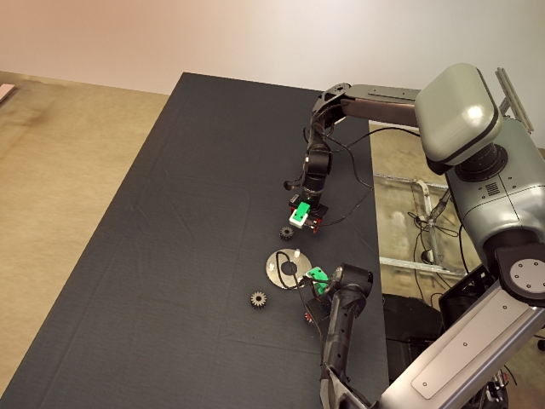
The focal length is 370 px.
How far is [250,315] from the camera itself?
0.999 metres

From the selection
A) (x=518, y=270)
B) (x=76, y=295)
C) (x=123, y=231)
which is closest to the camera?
(x=518, y=270)

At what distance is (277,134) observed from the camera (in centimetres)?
152.5

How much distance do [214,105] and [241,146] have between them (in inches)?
11.69

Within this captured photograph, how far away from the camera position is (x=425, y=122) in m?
0.640

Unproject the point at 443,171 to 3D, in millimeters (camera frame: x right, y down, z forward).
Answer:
(294, -56, 636)

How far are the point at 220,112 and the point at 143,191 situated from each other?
0.526 meters

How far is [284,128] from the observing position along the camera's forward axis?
1.555m

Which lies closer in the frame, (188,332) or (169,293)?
(188,332)

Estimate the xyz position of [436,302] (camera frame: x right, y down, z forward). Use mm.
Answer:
(923, 549, 2079)

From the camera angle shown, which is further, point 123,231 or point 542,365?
point 542,365

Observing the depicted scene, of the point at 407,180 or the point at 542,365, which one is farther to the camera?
the point at 407,180

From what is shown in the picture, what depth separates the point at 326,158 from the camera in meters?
0.951

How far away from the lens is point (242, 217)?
1.220 metres

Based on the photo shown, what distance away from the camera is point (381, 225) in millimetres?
2419

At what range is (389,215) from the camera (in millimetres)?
2483

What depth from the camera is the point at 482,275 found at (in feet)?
6.793

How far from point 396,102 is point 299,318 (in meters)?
0.635

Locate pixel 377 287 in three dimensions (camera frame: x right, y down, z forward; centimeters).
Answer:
(31.0, 24.5, 108.7)

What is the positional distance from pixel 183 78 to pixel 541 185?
1.528m

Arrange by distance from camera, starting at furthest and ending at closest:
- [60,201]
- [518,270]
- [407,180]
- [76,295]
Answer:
[407,180], [60,201], [76,295], [518,270]

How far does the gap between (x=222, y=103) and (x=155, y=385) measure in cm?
116.5

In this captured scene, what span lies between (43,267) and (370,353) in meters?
1.851
